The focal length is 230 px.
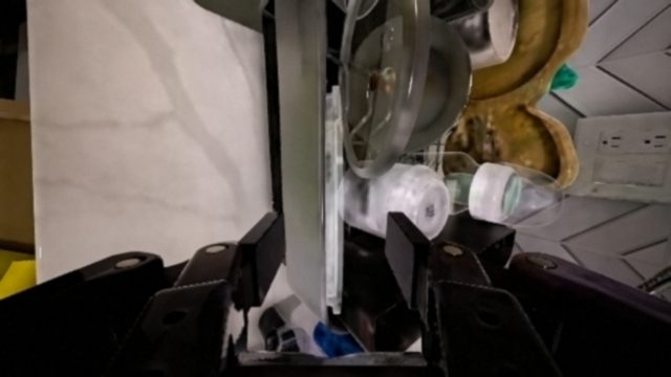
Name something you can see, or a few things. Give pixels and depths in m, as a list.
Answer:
- clear round lid [331,275]: 0.112 m

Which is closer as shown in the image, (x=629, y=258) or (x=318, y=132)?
(x=318, y=132)

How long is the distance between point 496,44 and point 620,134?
0.295m

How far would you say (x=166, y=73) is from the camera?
202 mm

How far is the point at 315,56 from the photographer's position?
0.491 feet

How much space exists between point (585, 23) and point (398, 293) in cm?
29.8

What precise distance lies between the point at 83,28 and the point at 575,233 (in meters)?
0.664

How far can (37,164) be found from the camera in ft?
0.543

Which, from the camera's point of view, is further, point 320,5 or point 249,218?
point 249,218

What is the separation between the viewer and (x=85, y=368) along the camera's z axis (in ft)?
0.167

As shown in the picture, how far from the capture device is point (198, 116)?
22.0 centimetres

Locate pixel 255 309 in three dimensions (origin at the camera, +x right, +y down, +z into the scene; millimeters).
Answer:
(-98, 148, 282)

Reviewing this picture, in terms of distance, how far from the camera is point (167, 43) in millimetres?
199

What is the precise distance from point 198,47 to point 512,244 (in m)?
0.458

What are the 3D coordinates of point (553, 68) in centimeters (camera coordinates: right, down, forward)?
(22.0, -12.2, 23.3)

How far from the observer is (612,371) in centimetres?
4.6

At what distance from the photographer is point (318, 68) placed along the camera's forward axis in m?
0.148

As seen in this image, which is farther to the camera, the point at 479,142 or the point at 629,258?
the point at 629,258
